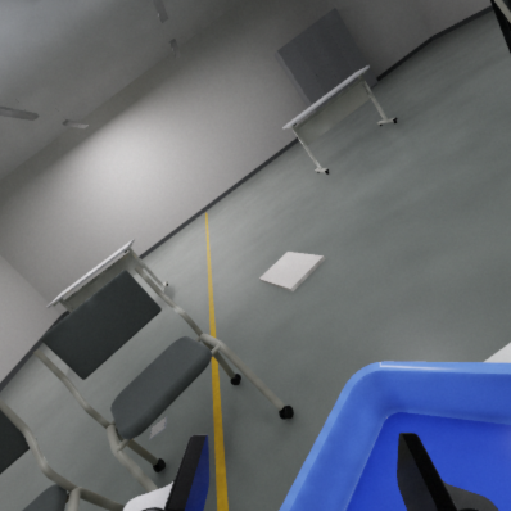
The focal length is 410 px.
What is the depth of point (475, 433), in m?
0.339
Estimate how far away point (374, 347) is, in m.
1.788
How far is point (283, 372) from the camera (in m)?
2.063
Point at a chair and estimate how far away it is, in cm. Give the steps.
Position in the image: (180, 372)
Edge pixels: (106, 430), (218, 339)
Apparent span = √((218 - 106)² + (430 - 339)²) = 144 px
Real span ≈ 59.5 cm
Distance = focal length · real span / apparent span = 410 · 59.5 / 144 = 169.4 cm
